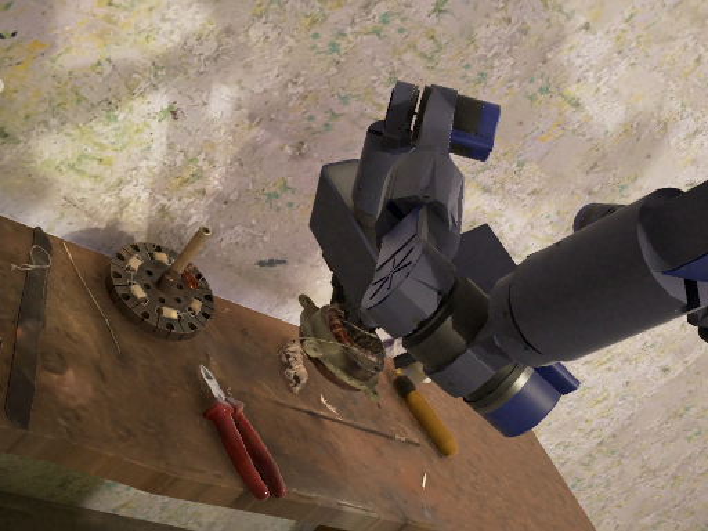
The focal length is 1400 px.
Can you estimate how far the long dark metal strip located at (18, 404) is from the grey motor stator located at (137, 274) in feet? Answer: 1 foot
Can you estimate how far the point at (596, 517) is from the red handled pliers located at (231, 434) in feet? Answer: 5 feet
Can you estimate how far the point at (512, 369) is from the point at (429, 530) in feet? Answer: 3 feet
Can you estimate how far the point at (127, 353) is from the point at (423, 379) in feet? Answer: 2 feet
